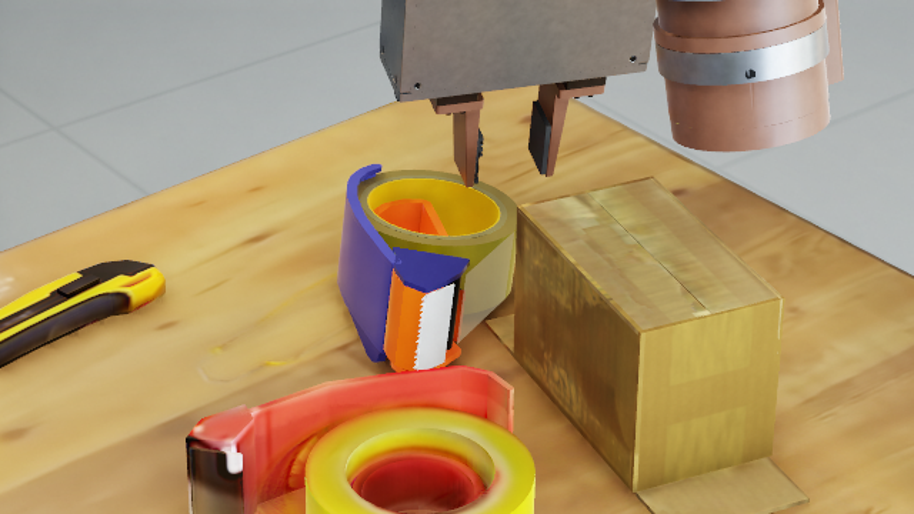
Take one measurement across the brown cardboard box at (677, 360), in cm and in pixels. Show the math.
True span ≈ 21.5 cm
Edges: (537, 201), (803, 503)
Span in pixels = sqrt((803 - 537)^2 + (503 - 201)^2) = 402 px
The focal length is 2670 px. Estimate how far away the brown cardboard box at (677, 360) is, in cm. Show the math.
Depth = focal length * true span / span in pixels = 2670 * 21.5 / 402 = 142.8 cm
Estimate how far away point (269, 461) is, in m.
1.357
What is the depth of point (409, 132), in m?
1.725
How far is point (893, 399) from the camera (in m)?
1.460
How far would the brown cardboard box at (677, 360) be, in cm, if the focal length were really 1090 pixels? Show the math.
Depth = focal length * true span / span in pixels = 1090 * 21.5 / 402 = 58.3 cm
